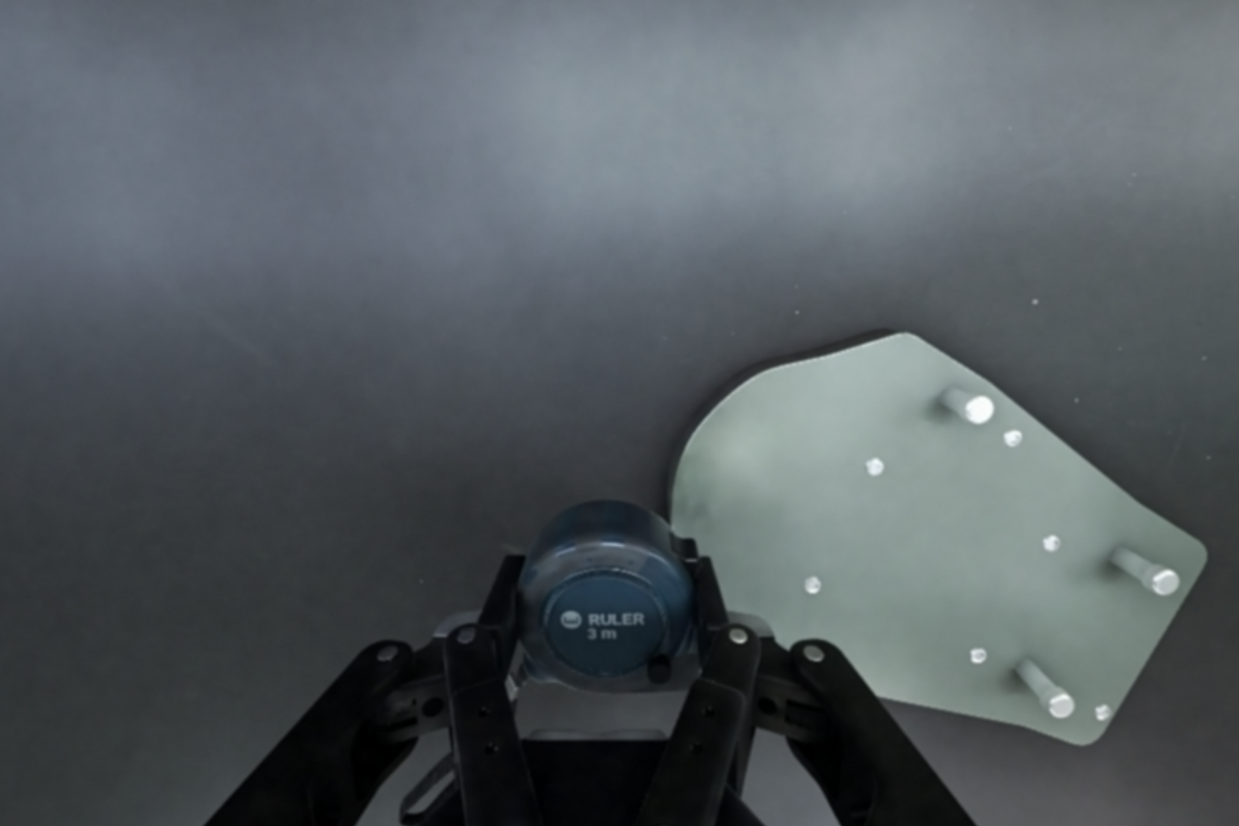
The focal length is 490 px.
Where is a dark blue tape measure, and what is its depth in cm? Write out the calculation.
Pixel: (634, 568)
Endpoints: (602, 694), (605, 499)
Size in the image = √((605 - 602)² + (694 - 499)²) = 195 px
Real size ≈ 6.3 cm
Depth = focal length · real size / size in the image = 490 · 6.3 / 195 = 15.8 cm
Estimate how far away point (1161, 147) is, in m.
0.240
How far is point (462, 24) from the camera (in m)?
0.222
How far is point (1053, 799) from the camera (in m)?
0.302
